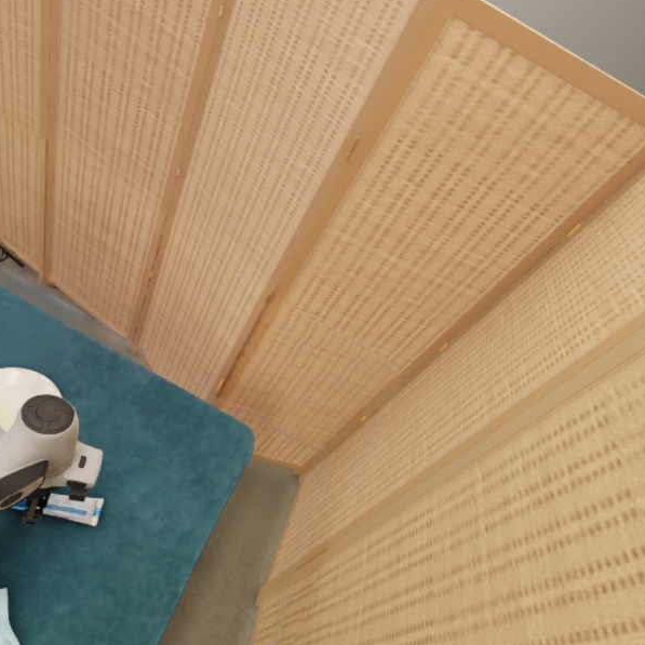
> How far away from the viewer does the spot at pixel [380, 311] sit in m? Leave out the unit.
1.32
> quick q: the spot at pixel [257, 428] farther from cam than the spot at pixel [376, 58]?
Yes.
> Estimate the extra distance from the camera to the spot at pixel [109, 295] compared with the spot at pixel [606, 459]. (in m) Leave out the unit.
1.32
> Tell me the distance between the spot at pixel [376, 58] and the spot at pixel [257, 428]. (in m) Leave out the unit.
1.28
> Estimate depth: the spot at pixel [42, 123]. (in m) Leave out the unit.
1.63
> The spot at pixel [274, 381] — depth in m? Leave out the unit.
1.58
> The spot at pixel [109, 295] from the spot at pixel [42, 123], distance in m? Leave out the unit.
0.65
